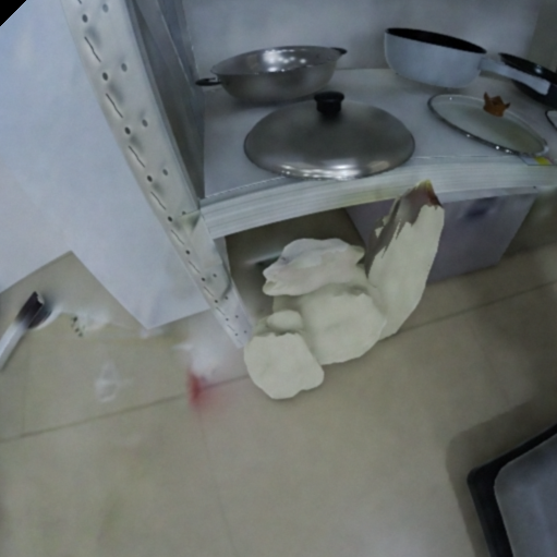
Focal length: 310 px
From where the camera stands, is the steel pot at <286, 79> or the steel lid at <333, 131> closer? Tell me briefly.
The steel lid is the nearer one.
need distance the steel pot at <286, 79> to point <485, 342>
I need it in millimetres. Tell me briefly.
I'd say 649 millimetres.
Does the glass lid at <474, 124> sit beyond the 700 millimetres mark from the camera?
Nope
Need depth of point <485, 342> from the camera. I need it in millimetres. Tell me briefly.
Estimated at 539 millimetres.
